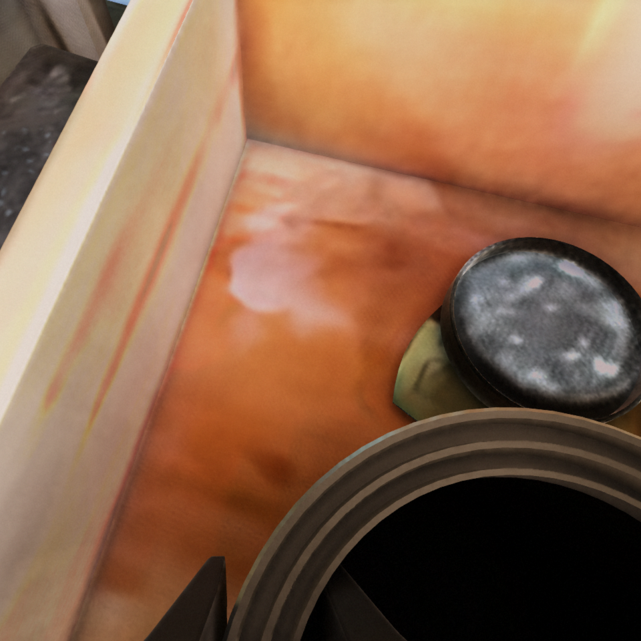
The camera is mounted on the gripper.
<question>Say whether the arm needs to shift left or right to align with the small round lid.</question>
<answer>right</answer>
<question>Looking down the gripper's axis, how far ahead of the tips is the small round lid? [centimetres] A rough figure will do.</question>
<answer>14 cm</answer>
